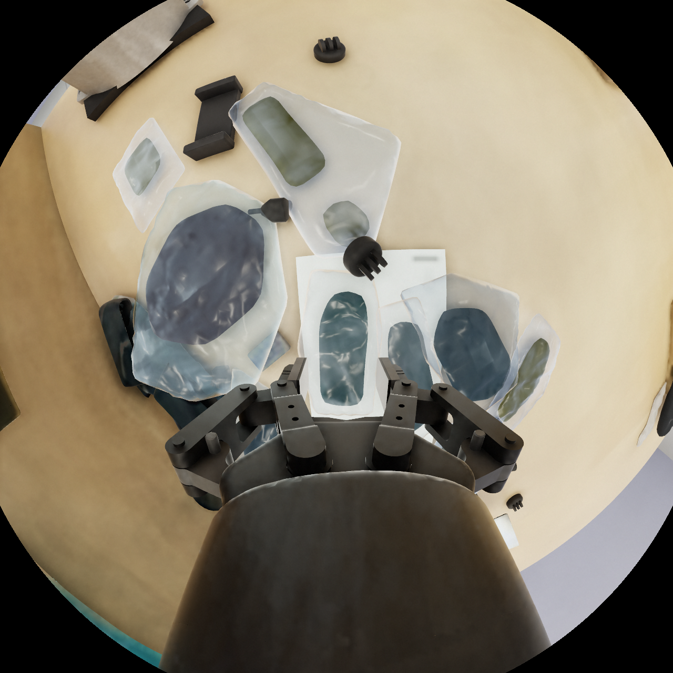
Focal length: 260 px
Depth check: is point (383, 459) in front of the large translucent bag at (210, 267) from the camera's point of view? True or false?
True.

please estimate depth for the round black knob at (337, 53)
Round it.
About 12 cm.

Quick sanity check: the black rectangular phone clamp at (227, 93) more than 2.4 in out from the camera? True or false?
True.

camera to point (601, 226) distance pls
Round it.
About 16 cm.

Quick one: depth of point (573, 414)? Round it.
About 23 cm.

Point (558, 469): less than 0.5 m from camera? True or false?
True.

